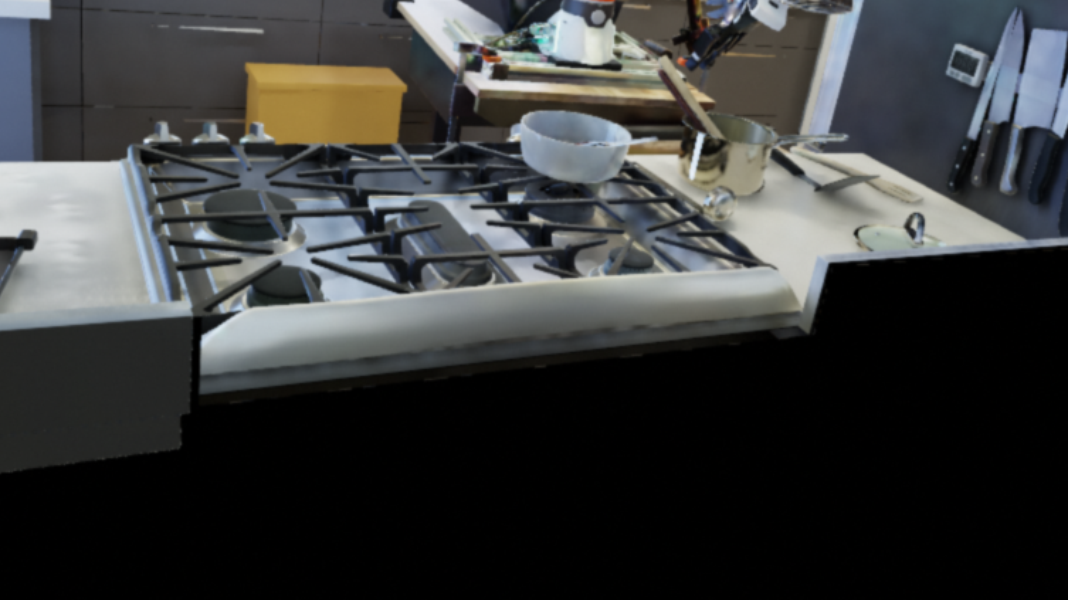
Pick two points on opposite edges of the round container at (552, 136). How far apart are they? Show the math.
True size ≈ 16.4 cm
Edge pixels: (520, 138), (625, 156)
Apparent size = √((625 - 520)² + (156 - 138)²) = 107 px
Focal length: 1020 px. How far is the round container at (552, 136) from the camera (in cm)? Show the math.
Depth = focal length × true size / apparent size = 1020 × 16.4 / 107 = 156.3 cm
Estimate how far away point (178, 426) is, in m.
0.952
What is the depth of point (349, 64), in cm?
346.0
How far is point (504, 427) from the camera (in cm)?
114.2
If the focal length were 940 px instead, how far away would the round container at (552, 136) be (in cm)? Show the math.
Depth = focal length × true size / apparent size = 940 × 16.4 / 107 = 144.1 cm
